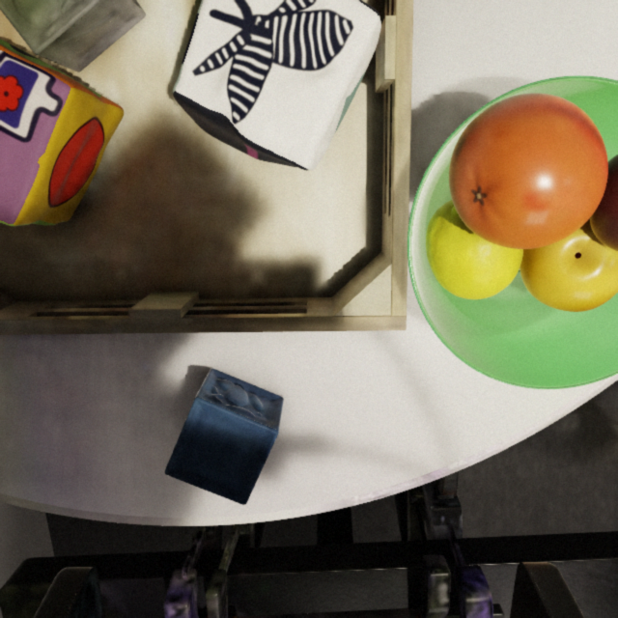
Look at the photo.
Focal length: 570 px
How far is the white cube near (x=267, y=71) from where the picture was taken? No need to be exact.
26 cm
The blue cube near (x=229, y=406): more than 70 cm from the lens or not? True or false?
false
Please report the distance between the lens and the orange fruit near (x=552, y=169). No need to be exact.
24 cm
